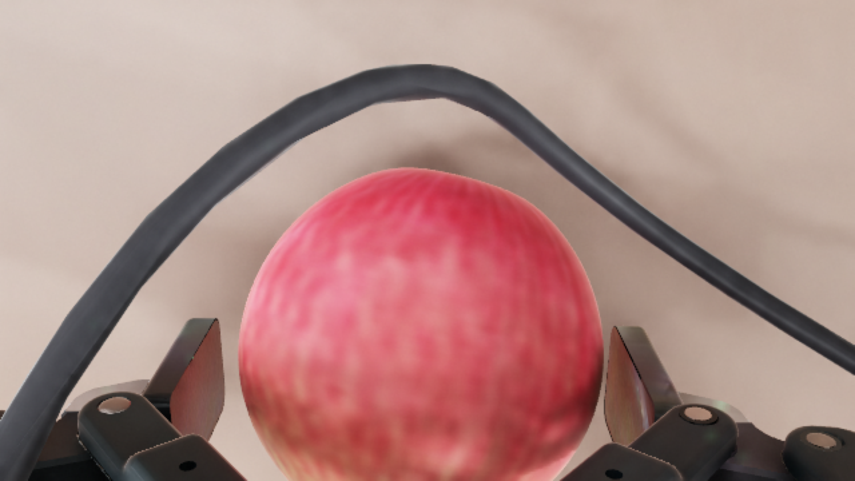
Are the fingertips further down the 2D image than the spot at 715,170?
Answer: Yes.
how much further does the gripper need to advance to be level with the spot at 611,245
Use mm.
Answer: 22 mm.
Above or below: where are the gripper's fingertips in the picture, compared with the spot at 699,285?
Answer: Below.
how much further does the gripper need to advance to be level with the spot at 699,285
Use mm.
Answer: 21 mm.
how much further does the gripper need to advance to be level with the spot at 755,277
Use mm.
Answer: 21 mm.
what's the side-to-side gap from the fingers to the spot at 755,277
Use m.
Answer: 0.088 m to the right.
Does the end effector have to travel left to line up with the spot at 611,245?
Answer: No.
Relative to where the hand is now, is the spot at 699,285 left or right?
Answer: Right.
